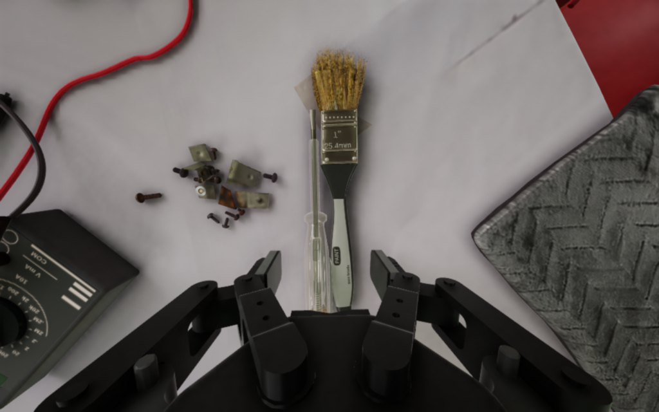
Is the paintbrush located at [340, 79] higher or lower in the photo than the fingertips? higher
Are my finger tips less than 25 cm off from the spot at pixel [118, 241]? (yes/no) yes
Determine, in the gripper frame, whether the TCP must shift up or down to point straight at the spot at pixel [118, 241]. up
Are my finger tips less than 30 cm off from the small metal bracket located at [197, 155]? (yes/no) yes
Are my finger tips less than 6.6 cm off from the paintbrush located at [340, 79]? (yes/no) no
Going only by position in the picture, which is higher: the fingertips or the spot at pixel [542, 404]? the fingertips
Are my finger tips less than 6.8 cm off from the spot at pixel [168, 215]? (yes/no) no
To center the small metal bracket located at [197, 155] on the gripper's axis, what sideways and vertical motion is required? left: 9.3 cm, up: 7.7 cm
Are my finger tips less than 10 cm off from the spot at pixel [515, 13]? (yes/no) no
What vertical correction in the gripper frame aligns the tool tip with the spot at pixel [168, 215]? up: 3.2 cm
